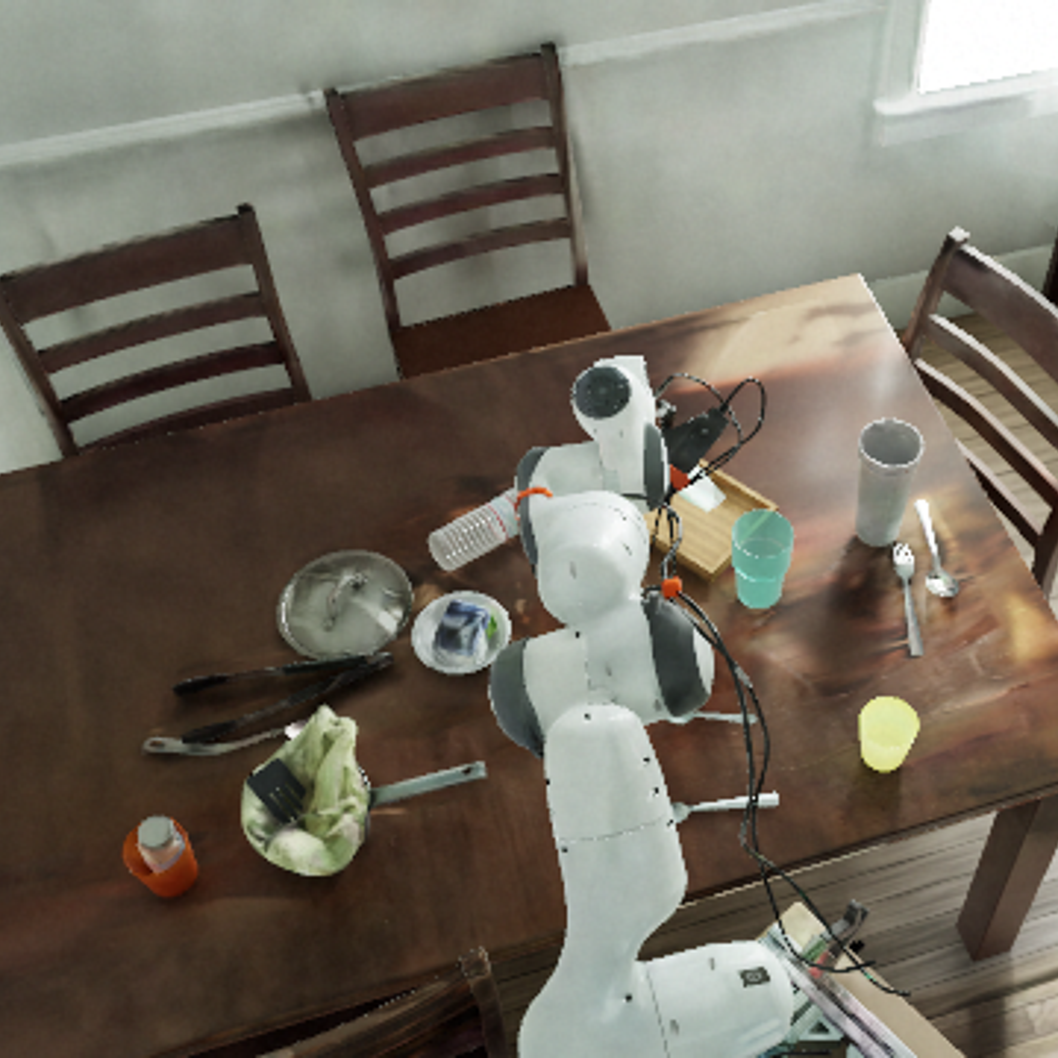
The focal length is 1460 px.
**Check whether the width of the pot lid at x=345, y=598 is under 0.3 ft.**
No

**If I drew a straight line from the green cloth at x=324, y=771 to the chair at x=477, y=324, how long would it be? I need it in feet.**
Approx. 4.1 ft

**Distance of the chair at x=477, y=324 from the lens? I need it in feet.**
Approx. 9.4 ft

